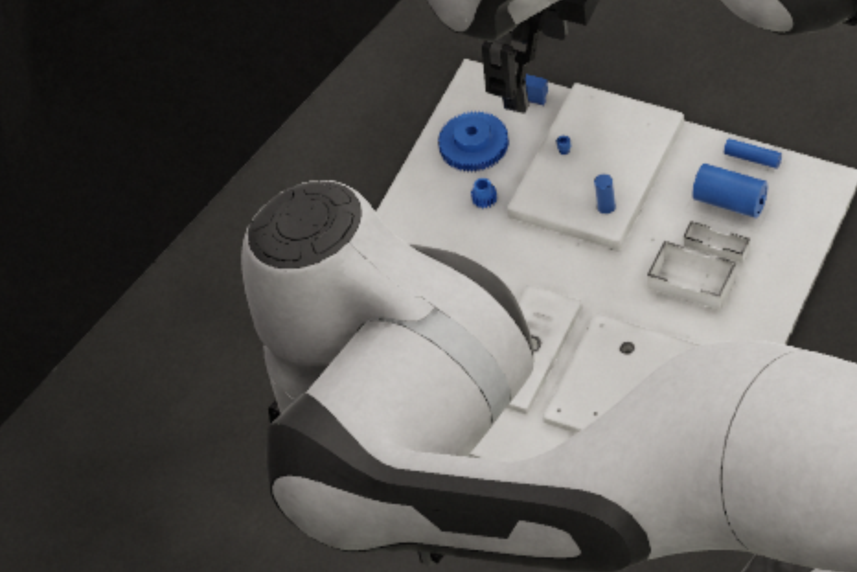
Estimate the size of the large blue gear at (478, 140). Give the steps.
Actual size ≈ 6.2 cm
Endpoints: (439, 150), (507, 133)
Size in pixels = √((507 - 439)² + (150 - 133)²) = 70 px
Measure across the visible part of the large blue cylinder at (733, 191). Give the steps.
Actual size ≈ 6.2 cm
Endpoints: (695, 180), (764, 200)
Size in pixels = √((764 - 695)² + (200 - 180)²) = 72 px
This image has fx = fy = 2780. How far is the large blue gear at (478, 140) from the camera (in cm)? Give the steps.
Depth = focal length · actual size / size in pixels = 2780 · 6.2 / 70 = 246.2 cm
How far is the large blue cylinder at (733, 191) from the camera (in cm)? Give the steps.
Depth = focal length · actual size / size in pixels = 2780 · 6.2 / 72 = 239.4 cm
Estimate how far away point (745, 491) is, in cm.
141.4
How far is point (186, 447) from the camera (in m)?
2.300
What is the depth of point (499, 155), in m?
2.452
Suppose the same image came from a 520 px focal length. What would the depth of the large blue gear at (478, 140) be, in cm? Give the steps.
Depth = focal length · actual size / size in pixels = 520 · 6.2 / 70 = 46.1 cm
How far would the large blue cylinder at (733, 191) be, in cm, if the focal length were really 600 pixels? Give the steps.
Depth = focal length · actual size / size in pixels = 600 · 6.2 / 72 = 51.7 cm
